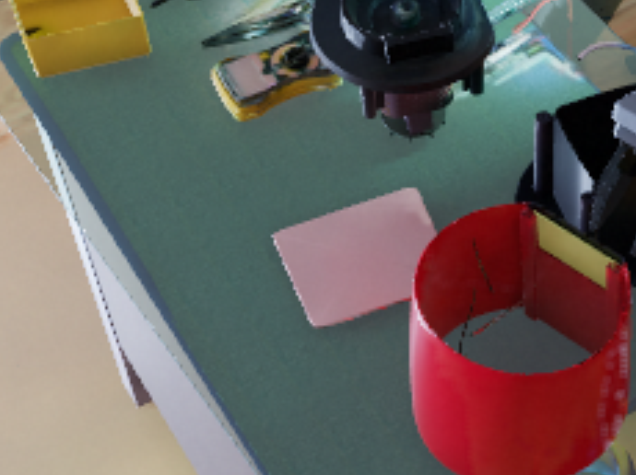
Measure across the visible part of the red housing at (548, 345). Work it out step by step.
True size ≈ 18.4 cm
Edges: (409, 345), (629, 345)
Apparent size = 629 - 409 = 220 px
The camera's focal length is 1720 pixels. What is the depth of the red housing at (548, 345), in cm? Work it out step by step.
Depth = focal length * true size / apparent size = 1720 * 18.4 / 220 = 143.9 cm
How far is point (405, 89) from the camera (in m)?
1.584
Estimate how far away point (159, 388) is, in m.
2.057
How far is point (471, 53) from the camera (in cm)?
160.6
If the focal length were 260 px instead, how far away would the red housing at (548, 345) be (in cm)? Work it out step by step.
Depth = focal length * true size / apparent size = 260 * 18.4 / 220 = 21.7 cm
